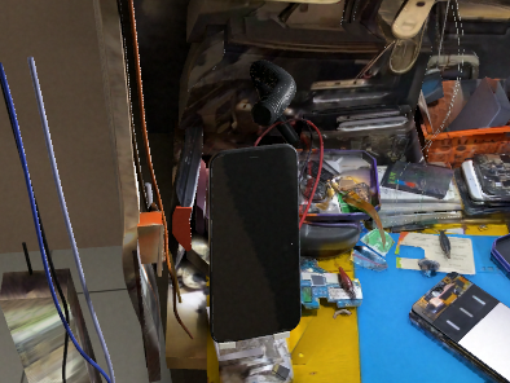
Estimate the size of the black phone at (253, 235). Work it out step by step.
Real size: about 17.5 cm
Opposite edges: (253, 147), (255, 337)
Size in pixels = sqrt((255 - 253)^2 + (337 - 147)^2) = 190 px
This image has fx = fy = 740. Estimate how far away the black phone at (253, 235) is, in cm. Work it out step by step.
Depth = focal length * real size / size in pixels = 740 * 17.5 / 190 = 68.2 cm
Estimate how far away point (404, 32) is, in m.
0.782
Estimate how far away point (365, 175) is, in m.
0.845
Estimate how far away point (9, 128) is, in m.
1.487
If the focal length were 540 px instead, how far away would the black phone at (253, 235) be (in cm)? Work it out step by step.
Depth = focal length * real size / size in pixels = 540 * 17.5 / 190 = 49.7 cm
